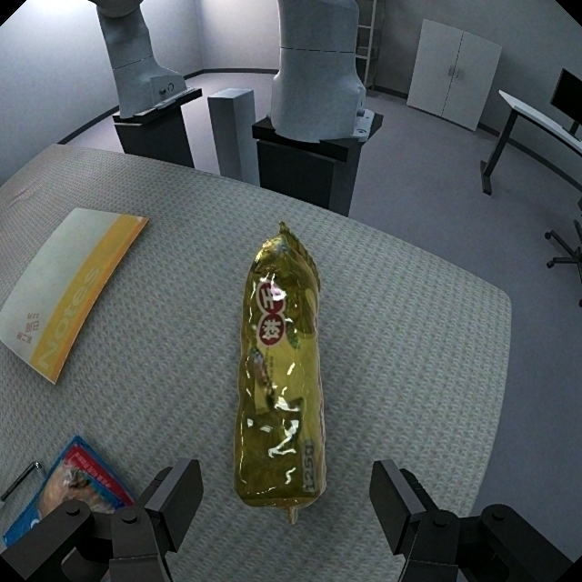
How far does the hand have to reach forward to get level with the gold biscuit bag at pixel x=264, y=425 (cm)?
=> 2.8 cm or so.
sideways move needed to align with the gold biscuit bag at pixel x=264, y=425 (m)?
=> Maybe 0.011 m to the left.
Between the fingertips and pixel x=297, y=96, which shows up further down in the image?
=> The fingertips are further down in the image.
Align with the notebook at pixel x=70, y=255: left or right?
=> Looks like left.
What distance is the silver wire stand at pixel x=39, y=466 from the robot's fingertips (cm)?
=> Estimated at 23.4 cm.
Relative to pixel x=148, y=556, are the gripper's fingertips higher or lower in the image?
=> In the image, the gripper's fingertips appear higher than pixel x=148, y=556.
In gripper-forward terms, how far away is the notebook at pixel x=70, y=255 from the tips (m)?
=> 0.149 m more.
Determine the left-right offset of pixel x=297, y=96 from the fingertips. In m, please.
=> My estimate is 0.012 m to the right.
